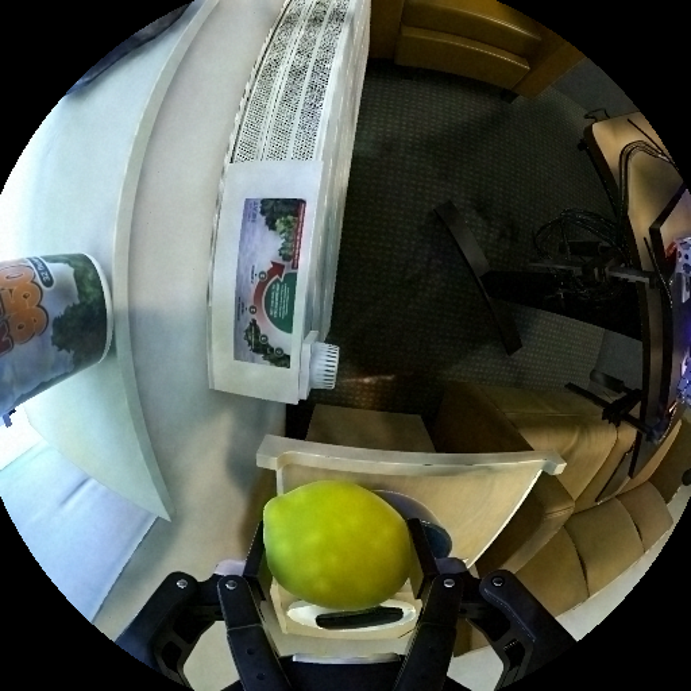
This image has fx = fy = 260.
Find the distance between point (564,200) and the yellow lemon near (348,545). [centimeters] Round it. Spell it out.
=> One hundred thirty-seven centimetres.
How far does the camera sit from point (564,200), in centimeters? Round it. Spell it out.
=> Seventy-three centimetres.
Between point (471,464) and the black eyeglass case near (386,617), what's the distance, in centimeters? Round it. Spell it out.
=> Thirty-five centimetres.
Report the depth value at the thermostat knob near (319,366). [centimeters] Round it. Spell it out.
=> Thirty-two centimetres.
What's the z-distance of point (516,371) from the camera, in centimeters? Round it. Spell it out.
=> Ninety-five centimetres.
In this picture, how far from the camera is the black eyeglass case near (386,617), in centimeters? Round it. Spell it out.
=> Twenty-seven centimetres.
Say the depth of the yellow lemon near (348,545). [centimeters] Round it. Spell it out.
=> Seven centimetres.
